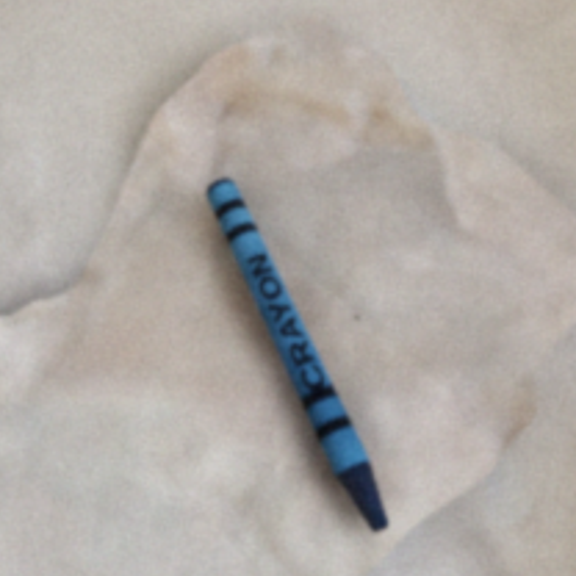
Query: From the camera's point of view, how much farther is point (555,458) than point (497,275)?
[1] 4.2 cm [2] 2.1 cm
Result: [1]
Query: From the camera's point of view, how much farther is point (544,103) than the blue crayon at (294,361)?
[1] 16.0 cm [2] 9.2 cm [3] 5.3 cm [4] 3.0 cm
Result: [3]
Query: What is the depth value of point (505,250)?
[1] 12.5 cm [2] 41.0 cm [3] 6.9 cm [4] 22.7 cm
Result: [4]
